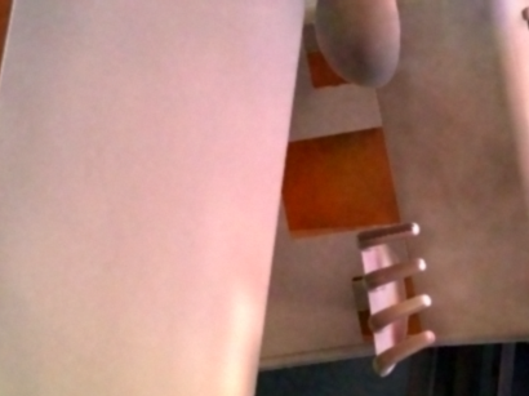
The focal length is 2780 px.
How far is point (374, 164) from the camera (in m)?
0.544
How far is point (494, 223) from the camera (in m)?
0.520
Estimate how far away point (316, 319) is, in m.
0.554
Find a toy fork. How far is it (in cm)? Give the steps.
Pixel: (387, 302)
Edge pixels: (380, 228), (402, 358)
Size in pixels = sqrt((402 - 380)**2 + (358 - 228)**2) = 132 px
Physical size ~ 2.4 cm
Depth = focal length * physical size / size in pixels = 2780 * 2.4 / 132 = 50.5 cm
